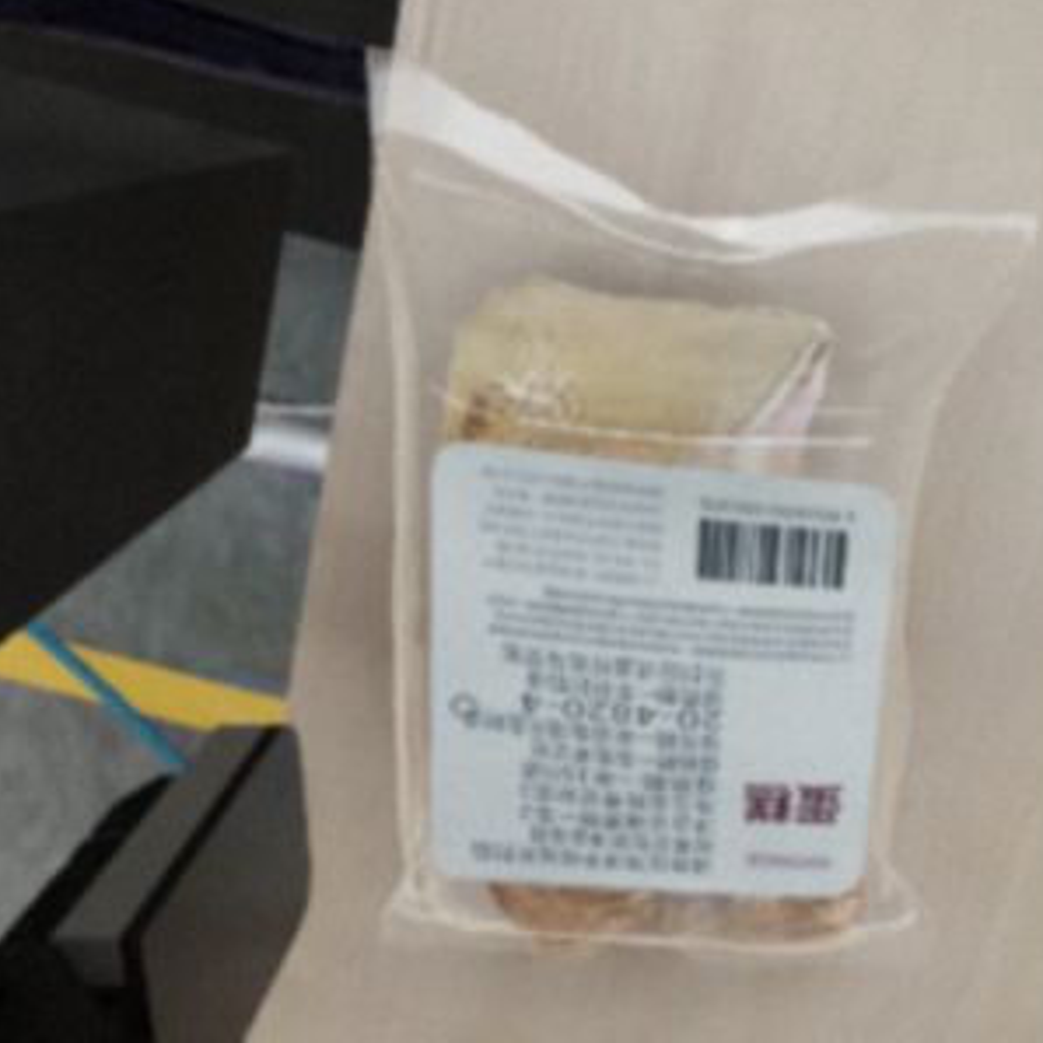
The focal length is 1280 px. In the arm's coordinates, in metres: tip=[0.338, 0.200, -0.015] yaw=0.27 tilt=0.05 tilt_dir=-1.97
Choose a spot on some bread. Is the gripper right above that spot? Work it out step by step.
Bread: pixel (579, 691)
Going straight down, the gripper lands at: (723, 599)
Offset right in the image ≈ -0.021 m
Offset up in the image ≈ -0.015 m
Image right, in the arm's axes = (cos(yaw), sin(yaw)) = (cos(0.27), sin(0.27)) = (0.964, 0.267)
Image up, in the arm's axes = (-sin(yaw), cos(yaw)) = (-0.267, 0.964)
Move = offset right × image right + offset up × image up = -0.021 × (0.964, 0.267) + (-0.015) × (-0.267, 0.964) = (-0.016, -0.020) m
Goal = tip + move = (0.338, 0.200) + (-0.016, -0.020) = (0.322, 0.180) m
Length of the move = √((-0.016)² + (-0.020)²) = 0.026 m
Lined up (within 0.02 m)? 0.026 ≥ 0.02, so no
